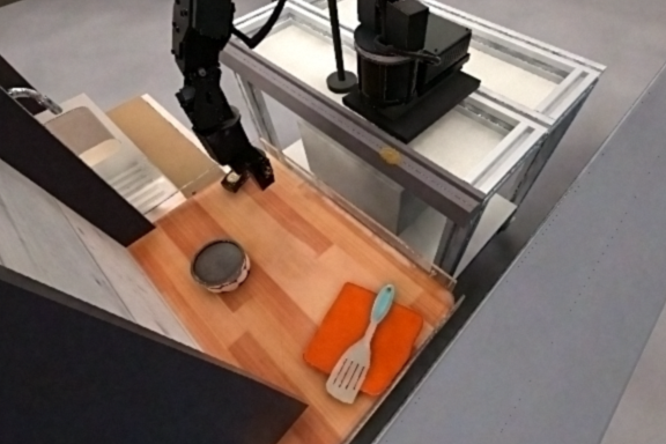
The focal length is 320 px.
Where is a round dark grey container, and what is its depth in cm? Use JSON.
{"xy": [227, 267], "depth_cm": 40.2}
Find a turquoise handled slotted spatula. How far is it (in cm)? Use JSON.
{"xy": [363, 356], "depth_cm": 35.7}
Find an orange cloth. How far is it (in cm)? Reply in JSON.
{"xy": [348, 330], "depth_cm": 37.7}
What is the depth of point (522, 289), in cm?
15.3
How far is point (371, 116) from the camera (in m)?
0.496
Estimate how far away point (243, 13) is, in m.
1.898
